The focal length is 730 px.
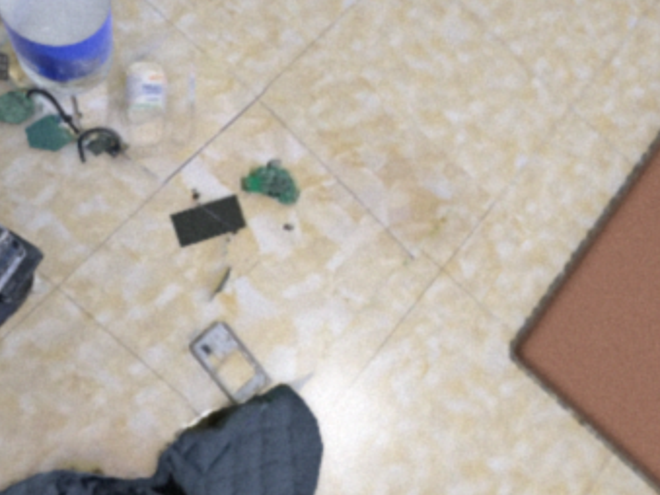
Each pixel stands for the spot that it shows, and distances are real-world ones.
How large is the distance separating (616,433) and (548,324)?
0.809 feet

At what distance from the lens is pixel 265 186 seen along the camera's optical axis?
1.398 metres

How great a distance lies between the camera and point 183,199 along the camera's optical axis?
4.469 ft

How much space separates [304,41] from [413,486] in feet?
2.923

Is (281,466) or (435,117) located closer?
(281,466)

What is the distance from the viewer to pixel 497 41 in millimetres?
1594

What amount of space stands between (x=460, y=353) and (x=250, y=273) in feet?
1.429

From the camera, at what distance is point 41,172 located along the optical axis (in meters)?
1.316

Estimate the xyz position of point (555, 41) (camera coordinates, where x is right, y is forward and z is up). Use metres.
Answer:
(0.519, 1.631, 0.472)

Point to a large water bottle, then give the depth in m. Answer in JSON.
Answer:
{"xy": [55, 55], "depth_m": 1.172}

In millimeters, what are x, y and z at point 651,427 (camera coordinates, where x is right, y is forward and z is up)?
(630, 1404, -353)

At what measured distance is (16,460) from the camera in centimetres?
121.5

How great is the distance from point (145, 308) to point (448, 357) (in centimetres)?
57.3

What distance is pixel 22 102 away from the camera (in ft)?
4.321

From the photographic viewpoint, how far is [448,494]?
4.458 feet

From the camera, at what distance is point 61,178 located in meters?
1.321

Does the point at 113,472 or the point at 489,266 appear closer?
the point at 113,472

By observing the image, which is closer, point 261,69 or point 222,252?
point 222,252

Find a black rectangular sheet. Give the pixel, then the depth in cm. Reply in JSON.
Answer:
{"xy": [228, 217], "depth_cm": 137.2}
